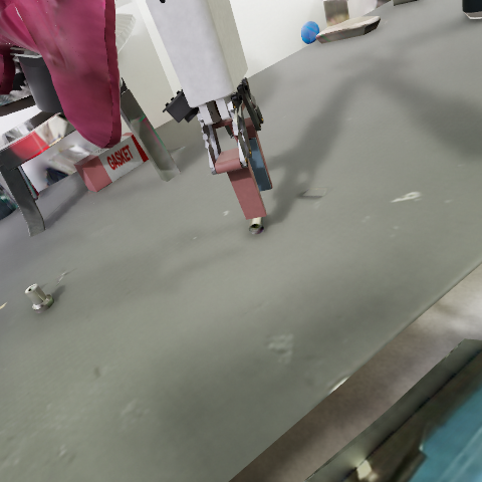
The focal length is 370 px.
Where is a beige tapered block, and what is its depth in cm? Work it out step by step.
Location: (351, 28)
Edges: (316, 38), (380, 20)
Size in the image = √((380 − 316)² + (38 − 20)²) = 66 px
Actual size ≈ 16.6 cm
Depth = focal length × actual size / size in the image = 370 × 16.6 / 66 = 93.1 cm
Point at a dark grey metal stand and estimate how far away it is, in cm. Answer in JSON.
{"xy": [34, 140], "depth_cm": 59.0}
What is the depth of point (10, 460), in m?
0.275
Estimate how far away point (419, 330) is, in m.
1.259
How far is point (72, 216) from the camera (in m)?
0.656
